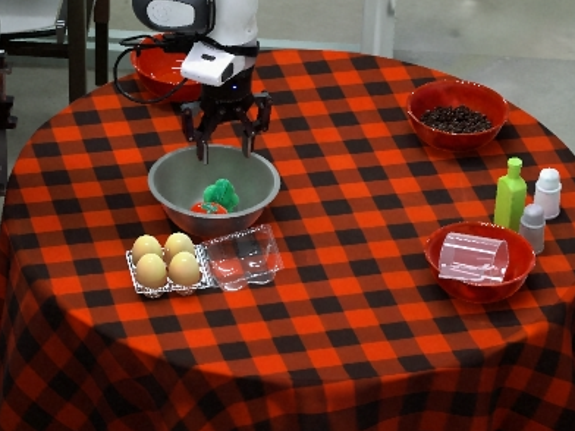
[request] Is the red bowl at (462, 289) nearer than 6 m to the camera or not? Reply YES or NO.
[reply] YES
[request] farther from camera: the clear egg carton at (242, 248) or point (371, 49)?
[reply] Point (371, 49)
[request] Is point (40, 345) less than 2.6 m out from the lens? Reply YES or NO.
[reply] NO
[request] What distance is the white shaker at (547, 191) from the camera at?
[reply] 4.4 m
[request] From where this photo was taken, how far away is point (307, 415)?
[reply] 4.1 m
